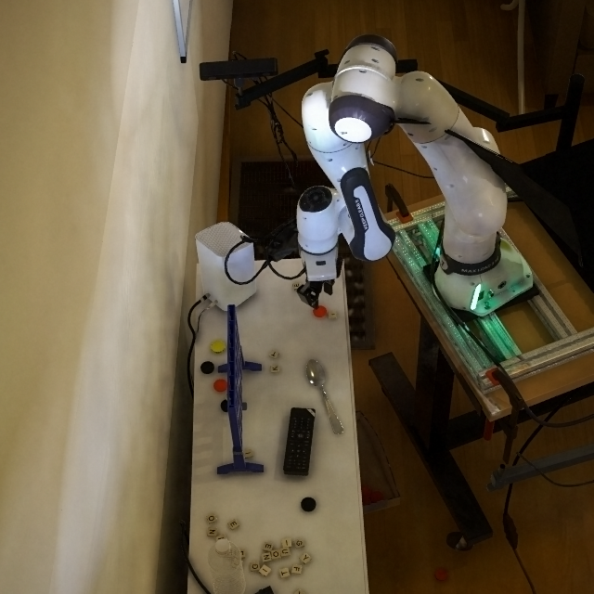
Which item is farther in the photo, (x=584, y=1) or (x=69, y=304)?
(x=584, y=1)

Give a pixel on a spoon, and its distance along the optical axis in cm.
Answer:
(317, 380), 263.5 cm

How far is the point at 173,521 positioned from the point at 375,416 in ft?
2.742

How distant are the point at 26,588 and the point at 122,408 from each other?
671 mm

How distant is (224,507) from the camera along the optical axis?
245.0cm

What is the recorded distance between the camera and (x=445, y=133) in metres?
2.164

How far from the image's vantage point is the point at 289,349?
269.4 cm

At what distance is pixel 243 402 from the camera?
2.550 metres

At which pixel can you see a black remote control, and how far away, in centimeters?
[303,436], 251.8 centimeters

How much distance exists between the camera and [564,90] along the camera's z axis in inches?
154.72

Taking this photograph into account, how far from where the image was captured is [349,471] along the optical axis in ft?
8.172

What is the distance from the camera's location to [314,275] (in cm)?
250.3

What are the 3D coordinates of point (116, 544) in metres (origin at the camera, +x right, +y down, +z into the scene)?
(-0.302, 0.414, 1.952)

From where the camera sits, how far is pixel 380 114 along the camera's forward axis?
210.0 cm

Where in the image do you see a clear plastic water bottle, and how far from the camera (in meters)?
[228,582], 2.237 meters

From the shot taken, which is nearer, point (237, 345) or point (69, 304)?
point (69, 304)

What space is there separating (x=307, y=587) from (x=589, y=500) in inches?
43.15

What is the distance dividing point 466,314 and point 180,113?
34.35 inches

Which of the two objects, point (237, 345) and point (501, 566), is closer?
point (237, 345)

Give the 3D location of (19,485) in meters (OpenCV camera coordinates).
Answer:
(-0.320, 0.217, 1.339)
